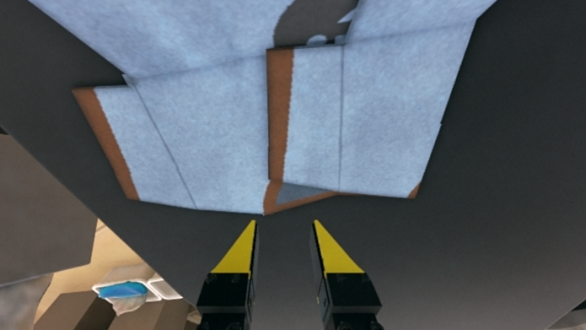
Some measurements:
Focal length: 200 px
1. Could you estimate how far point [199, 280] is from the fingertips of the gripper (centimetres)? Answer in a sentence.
The gap between the jaw tips and point [199, 280] is about 25.3 centimetres.
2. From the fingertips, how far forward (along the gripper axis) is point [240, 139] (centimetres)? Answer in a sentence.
Along the tool axis, point [240, 139] sits beyond the tool tip by 7.3 centimetres.
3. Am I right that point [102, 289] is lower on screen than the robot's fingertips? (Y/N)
Y.
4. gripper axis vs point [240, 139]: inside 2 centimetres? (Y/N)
N
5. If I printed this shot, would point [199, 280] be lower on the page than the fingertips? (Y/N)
Y.
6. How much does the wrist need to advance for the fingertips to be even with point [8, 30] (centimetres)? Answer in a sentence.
The along-axis distance from the fingertips to point [8, 30] works out to 7.7 centimetres.
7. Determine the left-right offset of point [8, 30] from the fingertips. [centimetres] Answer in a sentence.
The left/right displacement of point [8, 30] relative to the tool tip is 18.1 centimetres left.
